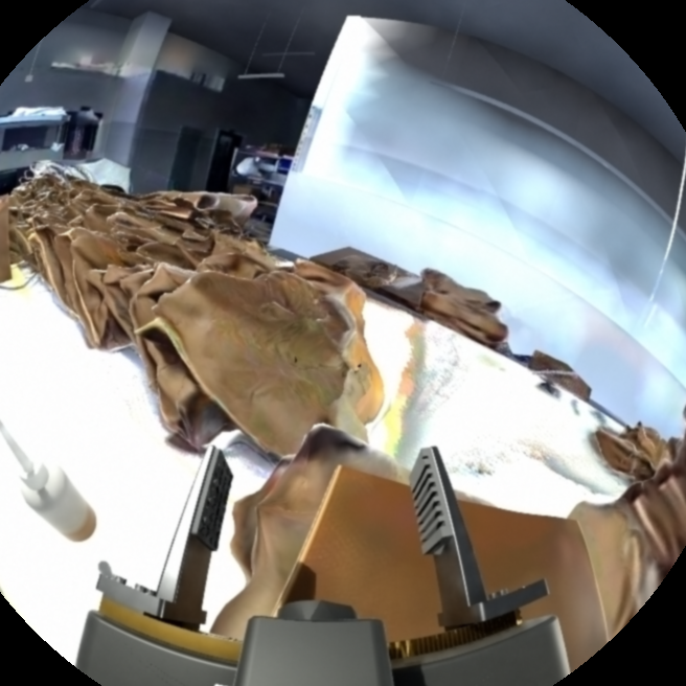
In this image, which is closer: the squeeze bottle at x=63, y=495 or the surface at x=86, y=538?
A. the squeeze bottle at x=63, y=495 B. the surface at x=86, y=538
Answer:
A. the squeeze bottle at x=63, y=495
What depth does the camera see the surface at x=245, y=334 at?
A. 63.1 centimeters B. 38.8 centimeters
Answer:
B. 38.8 centimeters
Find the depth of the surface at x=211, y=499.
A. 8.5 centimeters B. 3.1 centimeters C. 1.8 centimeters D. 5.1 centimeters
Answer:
A. 8.5 centimeters
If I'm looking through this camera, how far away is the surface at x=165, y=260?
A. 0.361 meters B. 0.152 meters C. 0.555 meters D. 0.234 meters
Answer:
C. 0.555 meters
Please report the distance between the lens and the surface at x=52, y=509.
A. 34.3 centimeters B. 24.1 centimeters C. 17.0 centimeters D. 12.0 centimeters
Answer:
D. 12.0 centimeters
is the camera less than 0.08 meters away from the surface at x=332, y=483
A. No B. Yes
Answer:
A. No
